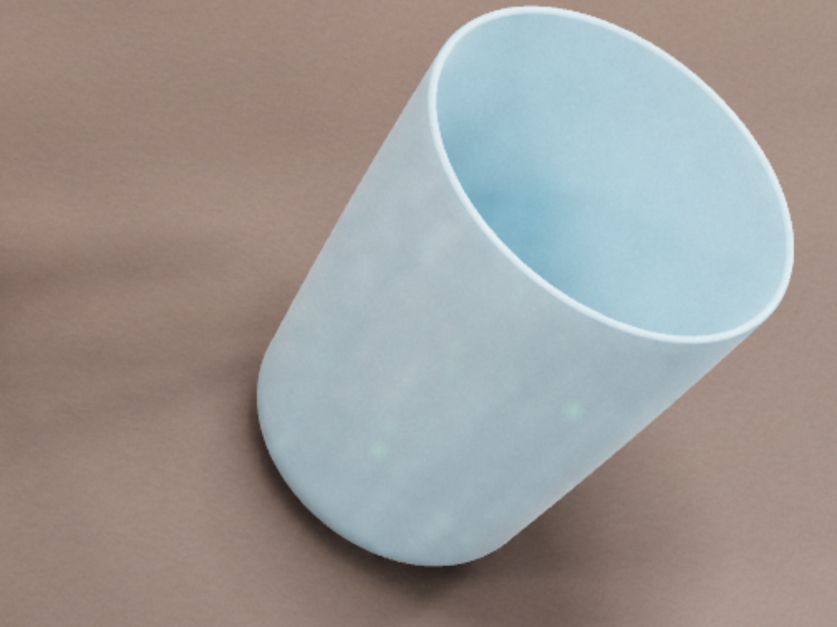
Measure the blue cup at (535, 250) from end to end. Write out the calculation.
True size ≈ 10.1 cm
Edge pixels: (294, 492), (704, 82)
Apparent size = √((704 - 294)² + (492 - 82)²) = 580 px
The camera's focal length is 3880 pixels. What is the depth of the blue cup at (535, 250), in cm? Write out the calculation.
Distance = focal length × true size / apparent size = 3880 × 10.1 / 580 = 67.6 cm
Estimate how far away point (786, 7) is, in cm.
84.9
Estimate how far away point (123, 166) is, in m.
0.714
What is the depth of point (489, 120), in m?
0.682
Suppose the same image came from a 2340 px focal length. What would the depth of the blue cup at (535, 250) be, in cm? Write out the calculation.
Distance = focal length × true size / apparent size = 2340 × 10.1 / 580 = 40.7 cm
